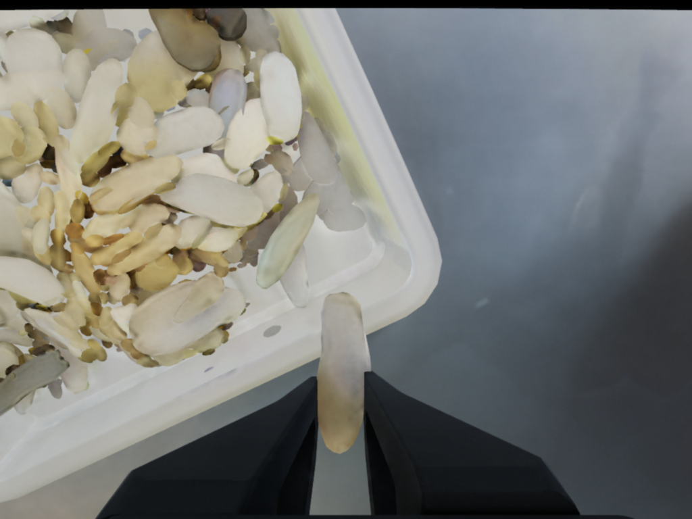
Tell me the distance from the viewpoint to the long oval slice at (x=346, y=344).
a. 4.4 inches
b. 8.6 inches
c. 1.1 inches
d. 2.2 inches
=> a
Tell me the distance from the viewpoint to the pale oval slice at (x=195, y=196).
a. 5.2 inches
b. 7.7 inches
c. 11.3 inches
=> a
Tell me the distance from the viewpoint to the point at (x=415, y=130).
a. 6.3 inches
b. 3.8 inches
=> a
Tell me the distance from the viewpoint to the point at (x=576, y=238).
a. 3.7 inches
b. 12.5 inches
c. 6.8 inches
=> c
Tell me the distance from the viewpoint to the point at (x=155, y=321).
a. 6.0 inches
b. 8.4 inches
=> a
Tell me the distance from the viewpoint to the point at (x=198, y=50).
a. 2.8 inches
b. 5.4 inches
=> b
